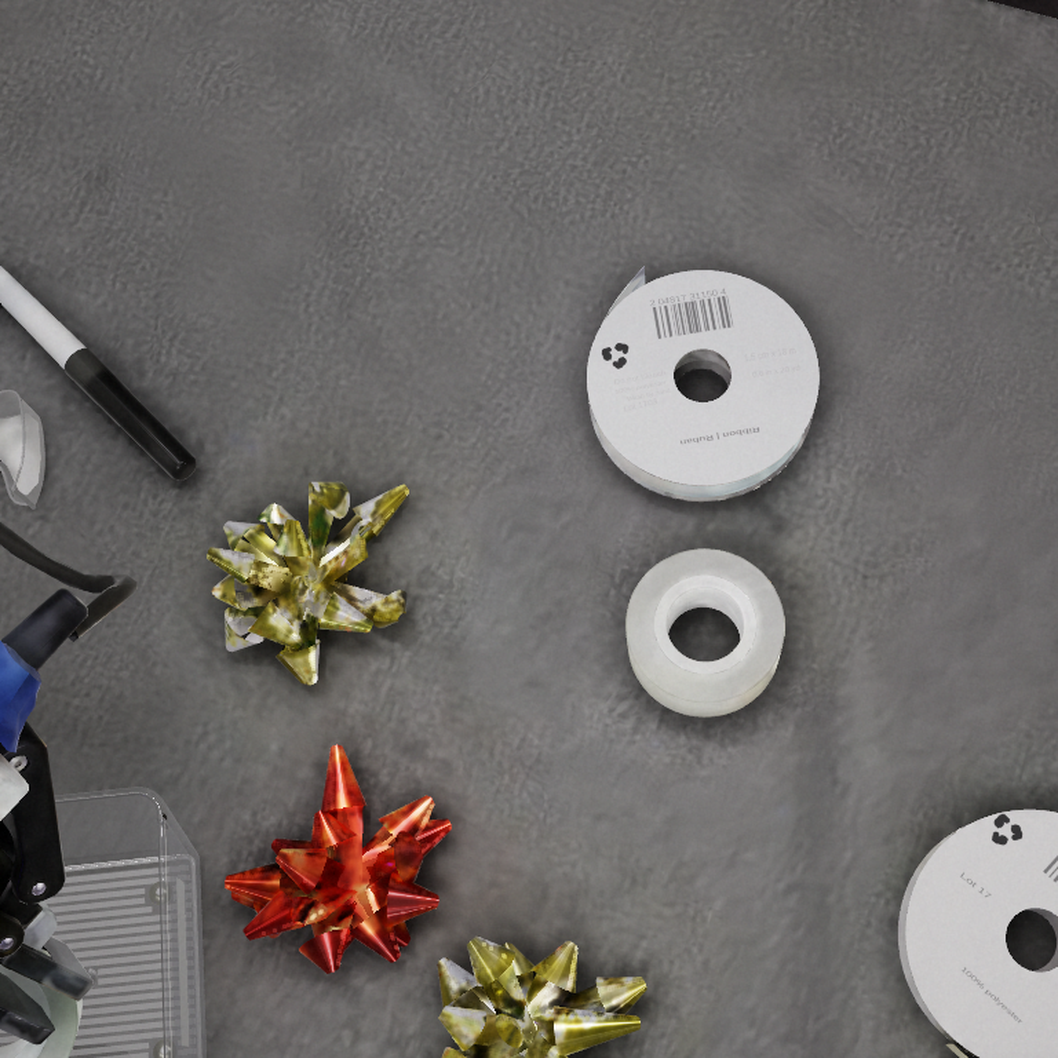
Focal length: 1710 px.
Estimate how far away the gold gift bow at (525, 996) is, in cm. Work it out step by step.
True size ≈ 6.5 cm
Edge pixels: (440, 996), (640, 996)
Size in pixels = 640 - 440 = 200 px
Depth = focal length * true size / size in pixels = 1710 * 6.5 / 200 = 55.6 cm
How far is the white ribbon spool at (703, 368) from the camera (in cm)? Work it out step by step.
True size ≈ 8.4 cm
Edge pixels: (687, 501), (716, 271)
Size in pixels = sqrt((716 - 687)^2 + (501 - 271)^2) = 232 px
Depth = focal length * true size / size in pixels = 1710 * 8.4 / 232 = 61.9 cm
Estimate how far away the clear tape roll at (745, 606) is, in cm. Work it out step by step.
True size ≈ 5.8 cm
Edge pixels: (705, 548), (705, 717)
Size in pixels = 717 - 548 = 169 px
Depth = focal length * true size / size in pixels = 1710 * 5.8 / 169 = 58.7 cm
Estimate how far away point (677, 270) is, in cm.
63.9
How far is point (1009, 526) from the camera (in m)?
0.60
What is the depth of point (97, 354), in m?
0.65
